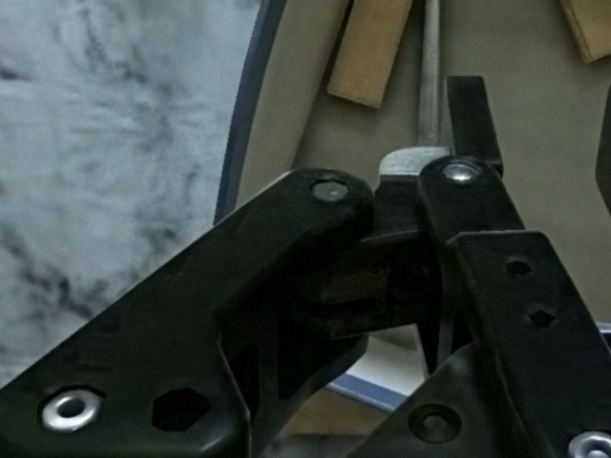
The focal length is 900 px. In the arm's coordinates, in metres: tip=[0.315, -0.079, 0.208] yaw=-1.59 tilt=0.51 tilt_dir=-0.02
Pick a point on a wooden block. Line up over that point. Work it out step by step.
Wooden block: at (358, 52)
Going straight down, the gripper lands at: (435, 162)
Error right in the picture ≈ -0.038 m
Error up in the picture ≈ 0.049 m
Picture right, in the arm's axes = (cos(yaw), sin(yaw)) = (cos(-1.59), sin(-1.59)) = (-0.019, -1.000)
Picture up, in the arm's axes = (-sin(yaw), cos(yaw)) = (1.000, -0.019)
Move = error right × picture right + error up × picture up = -0.038 × (-0.019, -1.000) + 0.049 × (1.000, -0.019) = (0.050, 0.037) m
New position = tip + move = (0.315, -0.079) + (0.050, 0.037) = (0.365, -0.042) m
Length of the move = √(0.050² + 0.037²) = 0.062 m
Lined up before the move (within 0.02 m)? 0.062 ≥ 0.02, so no
